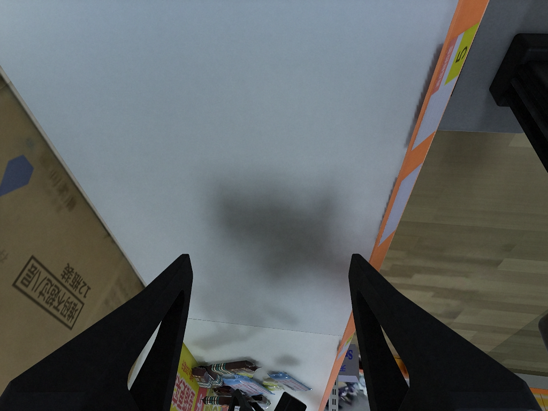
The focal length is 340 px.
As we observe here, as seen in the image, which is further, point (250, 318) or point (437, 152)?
point (437, 152)

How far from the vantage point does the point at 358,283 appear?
132mm

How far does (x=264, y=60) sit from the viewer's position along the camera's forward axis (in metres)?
0.214

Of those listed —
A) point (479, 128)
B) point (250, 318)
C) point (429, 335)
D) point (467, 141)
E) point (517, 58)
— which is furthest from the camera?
point (467, 141)

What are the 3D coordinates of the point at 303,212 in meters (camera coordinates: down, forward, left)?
(0.007, 0.323, -0.028)

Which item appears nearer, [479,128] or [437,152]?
[479,128]

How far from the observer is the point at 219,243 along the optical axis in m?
0.382

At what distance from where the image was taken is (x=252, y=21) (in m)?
0.197

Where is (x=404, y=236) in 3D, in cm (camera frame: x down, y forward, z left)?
(16.5, 180.0, -69.7)

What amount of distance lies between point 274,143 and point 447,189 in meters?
1.466

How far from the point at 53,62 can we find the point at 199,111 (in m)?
0.103

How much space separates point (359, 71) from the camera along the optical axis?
211mm

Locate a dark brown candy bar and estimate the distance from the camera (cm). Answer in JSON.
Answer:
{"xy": [212, 401], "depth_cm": 66.2}

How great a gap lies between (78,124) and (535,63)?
95.8 centimetres

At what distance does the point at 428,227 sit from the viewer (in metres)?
1.719

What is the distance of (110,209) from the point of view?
36.0 centimetres

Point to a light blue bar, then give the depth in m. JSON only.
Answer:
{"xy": [290, 385], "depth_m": 0.793}

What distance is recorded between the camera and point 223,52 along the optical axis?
213 millimetres

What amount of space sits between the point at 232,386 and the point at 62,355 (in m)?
0.890
